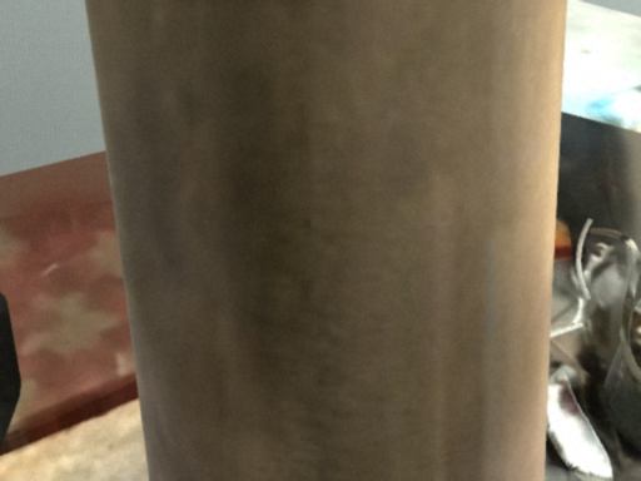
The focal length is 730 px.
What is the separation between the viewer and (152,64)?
70 millimetres

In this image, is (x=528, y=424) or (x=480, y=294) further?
(x=528, y=424)

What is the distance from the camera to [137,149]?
7.8 cm

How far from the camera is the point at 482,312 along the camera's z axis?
0.085 meters

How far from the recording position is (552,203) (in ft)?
0.297

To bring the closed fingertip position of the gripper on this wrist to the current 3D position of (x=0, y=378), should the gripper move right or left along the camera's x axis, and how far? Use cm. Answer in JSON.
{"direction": "left", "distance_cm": 4.5}

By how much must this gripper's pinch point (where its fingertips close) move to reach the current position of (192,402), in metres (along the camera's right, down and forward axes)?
(-0.023, 0.008, 0.003)

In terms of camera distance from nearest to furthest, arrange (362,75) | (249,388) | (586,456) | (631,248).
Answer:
(362,75), (249,388), (586,456), (631,248)

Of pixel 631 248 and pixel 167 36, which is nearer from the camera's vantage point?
pixel 167 36

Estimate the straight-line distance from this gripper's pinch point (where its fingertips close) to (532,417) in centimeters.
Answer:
3.1

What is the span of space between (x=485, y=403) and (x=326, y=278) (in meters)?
0.031

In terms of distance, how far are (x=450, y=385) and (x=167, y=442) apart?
0.141ft

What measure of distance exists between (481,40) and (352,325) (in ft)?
0.106

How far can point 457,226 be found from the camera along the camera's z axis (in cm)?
7.6

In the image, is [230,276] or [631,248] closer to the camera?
[230,276]

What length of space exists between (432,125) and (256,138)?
0.017m

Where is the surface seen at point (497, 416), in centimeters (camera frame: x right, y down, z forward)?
(2.3, 2.3, 9.6)

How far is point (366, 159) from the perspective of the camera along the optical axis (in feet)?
0.228

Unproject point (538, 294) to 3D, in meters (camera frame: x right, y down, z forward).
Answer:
(0.028, 0.007, 0.094)

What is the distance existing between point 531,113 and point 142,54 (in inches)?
1.58

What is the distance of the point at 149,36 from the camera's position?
0.225 feet

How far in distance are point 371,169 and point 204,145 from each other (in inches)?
0.65

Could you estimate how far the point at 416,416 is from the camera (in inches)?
3.47

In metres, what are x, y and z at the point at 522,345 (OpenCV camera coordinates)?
(0.026, 0.014, 0.094)

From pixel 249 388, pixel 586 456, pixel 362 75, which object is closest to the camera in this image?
pixel 362 75

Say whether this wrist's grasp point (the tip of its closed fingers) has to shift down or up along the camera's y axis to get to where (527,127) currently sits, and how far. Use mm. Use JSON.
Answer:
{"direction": "up", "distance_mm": 24}

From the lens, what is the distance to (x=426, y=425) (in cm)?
8.9
